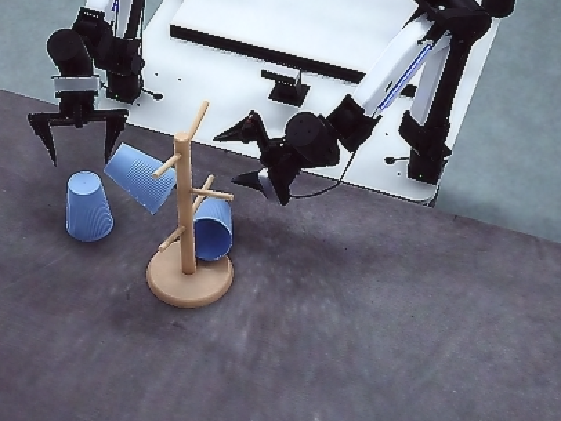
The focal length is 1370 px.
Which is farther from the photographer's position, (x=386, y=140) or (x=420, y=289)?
(x=386, y=140)

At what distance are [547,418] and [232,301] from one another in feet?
1.81

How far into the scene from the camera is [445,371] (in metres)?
2.23

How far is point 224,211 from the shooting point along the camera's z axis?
7.735 feet

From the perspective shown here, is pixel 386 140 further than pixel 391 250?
Yes

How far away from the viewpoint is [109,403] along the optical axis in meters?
2.17

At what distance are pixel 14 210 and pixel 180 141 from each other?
485mm

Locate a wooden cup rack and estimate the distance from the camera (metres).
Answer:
(210, 283), 2.323 metres

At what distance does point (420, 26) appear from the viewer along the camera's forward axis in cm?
221.6

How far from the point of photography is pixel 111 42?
7.991ft

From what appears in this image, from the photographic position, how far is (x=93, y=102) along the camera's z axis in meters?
2.35

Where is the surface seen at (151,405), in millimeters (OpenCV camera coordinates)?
(-205, 310, 2172)

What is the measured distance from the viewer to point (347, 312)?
2.30m

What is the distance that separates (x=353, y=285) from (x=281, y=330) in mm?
158

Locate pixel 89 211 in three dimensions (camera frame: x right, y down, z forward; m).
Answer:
(-0.329, 0.002, 2.353)

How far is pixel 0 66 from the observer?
3804 mm

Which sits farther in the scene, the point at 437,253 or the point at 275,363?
the point at 437,253

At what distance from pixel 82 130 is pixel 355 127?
23.18 inches
